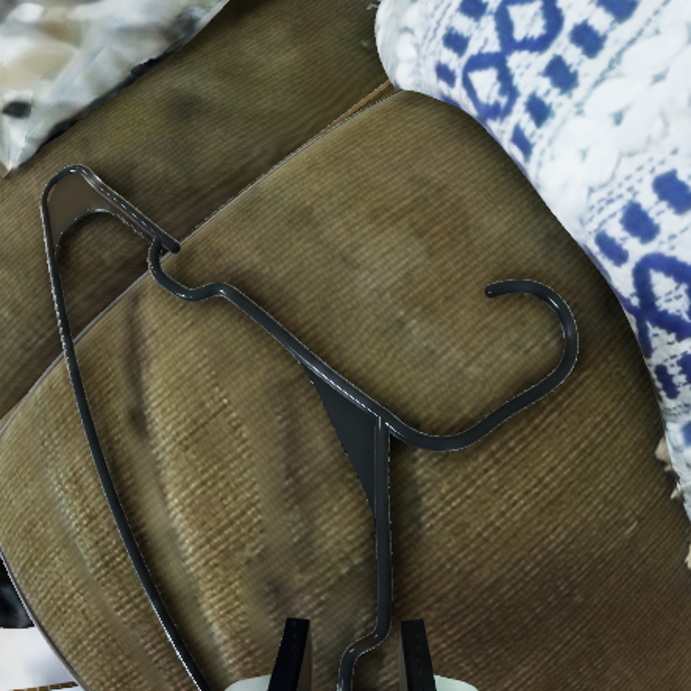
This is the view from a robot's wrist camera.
* **Wrist camera up/down from the tool axis toward the black clothes hanger @ column 367, row 437:** up
* **the black clothes hanger @ column 367, row 437 sideways correction:** right 0.3 centimeters
* **pixel column 195, row 382 vert. offset from the gripper's centerline, wrist cam:** up 6.5 centimeters
* **end effector centering move for pixel column 465, row 312:** right 4.8 centimeters, then up 9.7 centimeters
* **fingertip-to-pixel column 195, row 382 lateral offset:** left 7.5 centimeters
